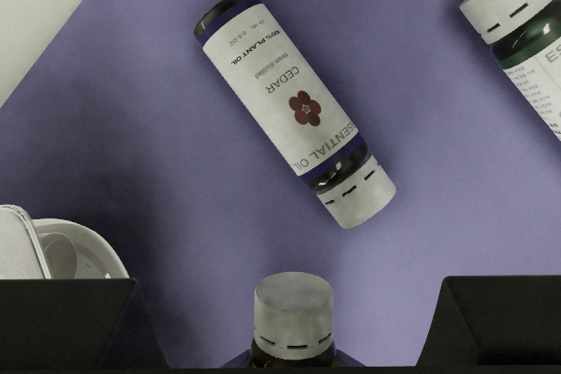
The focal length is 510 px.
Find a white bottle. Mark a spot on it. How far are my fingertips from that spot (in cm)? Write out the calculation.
Where the fingertips would meet: at (290, 362), depth ~ 15.1 cm
White bottle: at (243, 35), depth ~ 14.9 cm
Ahead = object depth - fingertip depth = 14.9 - 15.1 = -0.2 cm
Right of the fingertips ~ -1.4 cm
Down from the fingertips ~ -9.6 cm
Distance = sqrt(ahead**2 + right**2 + down**2) = sqrt((-0.2)**2 + (-1.4)**2 + (-9.6)**2) = 9.7 cm
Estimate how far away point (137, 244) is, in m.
0.20
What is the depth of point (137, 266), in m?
0.20
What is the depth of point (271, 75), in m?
0.15
